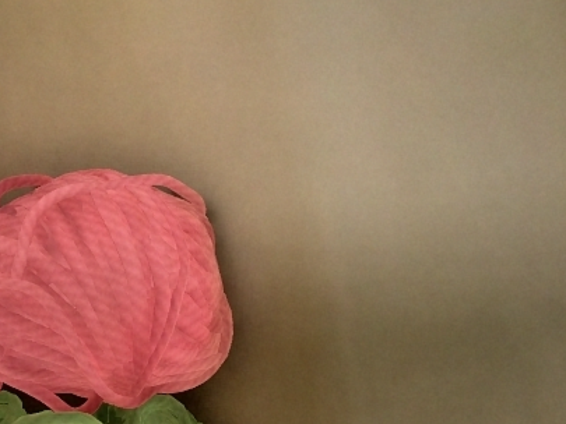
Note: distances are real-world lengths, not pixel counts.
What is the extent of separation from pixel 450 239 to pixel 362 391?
38mm

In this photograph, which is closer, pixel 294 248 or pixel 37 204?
pixel 37 204

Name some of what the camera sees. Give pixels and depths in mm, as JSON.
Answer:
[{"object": "salmon pink yarn skein", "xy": [80, 303], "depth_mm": 221}]

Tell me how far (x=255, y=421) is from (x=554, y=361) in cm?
6.5

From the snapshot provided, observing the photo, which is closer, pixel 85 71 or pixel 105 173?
pixel 105 173

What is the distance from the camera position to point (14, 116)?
0.263m

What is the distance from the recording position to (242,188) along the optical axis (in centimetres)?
26.4

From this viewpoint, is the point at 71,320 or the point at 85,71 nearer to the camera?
the point at 71,320

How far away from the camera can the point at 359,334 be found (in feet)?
0.863

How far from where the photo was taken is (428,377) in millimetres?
263

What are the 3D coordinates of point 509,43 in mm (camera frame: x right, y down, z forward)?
(49, -37, 267)

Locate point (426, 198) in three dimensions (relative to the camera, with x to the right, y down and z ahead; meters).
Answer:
(0.031, -0.003, 0.265)

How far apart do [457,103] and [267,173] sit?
0.044 meters

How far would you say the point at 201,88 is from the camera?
264 mm

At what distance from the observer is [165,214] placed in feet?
0.762

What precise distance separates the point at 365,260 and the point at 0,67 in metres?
0.091

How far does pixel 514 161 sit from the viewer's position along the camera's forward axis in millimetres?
266

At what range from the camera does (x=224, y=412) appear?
262mm
